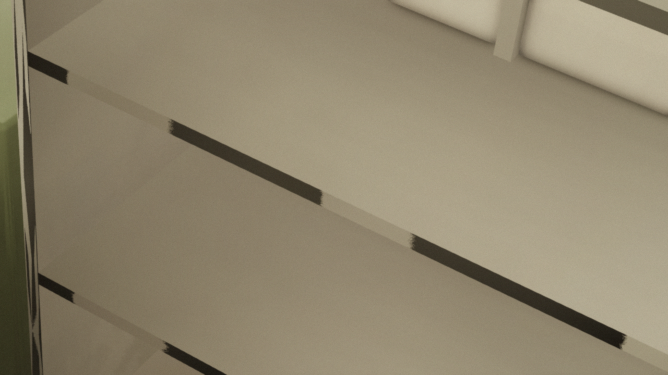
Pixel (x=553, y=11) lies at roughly 1.47 meters from the camera.
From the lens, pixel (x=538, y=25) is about 1.49 meters away.
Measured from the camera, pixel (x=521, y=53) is 1.52 meters away.
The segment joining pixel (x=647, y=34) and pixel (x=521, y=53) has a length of 0.14 meters.
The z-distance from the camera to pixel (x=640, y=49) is 1.44 meters.
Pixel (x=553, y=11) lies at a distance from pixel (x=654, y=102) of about 0.13 meters.
